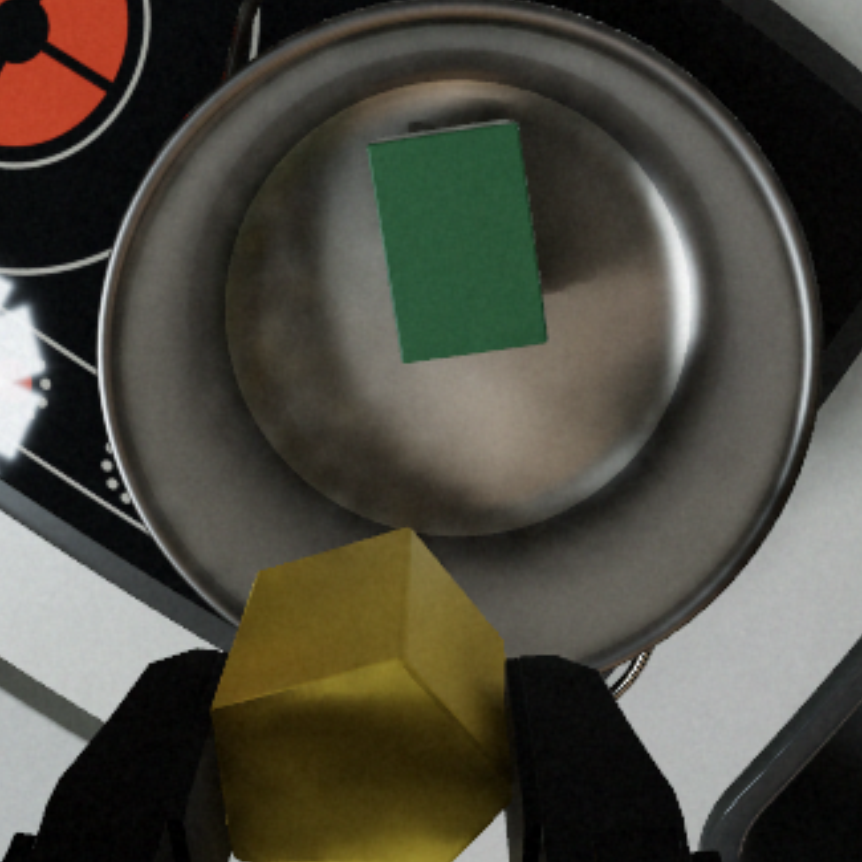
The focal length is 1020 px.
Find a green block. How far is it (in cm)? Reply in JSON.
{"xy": [436, 274], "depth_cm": 17.0}
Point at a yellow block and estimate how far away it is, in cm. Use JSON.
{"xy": [380, 789], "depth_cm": 11.8}
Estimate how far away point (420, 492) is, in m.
0.222
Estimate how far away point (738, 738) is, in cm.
24.5
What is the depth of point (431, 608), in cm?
13.3
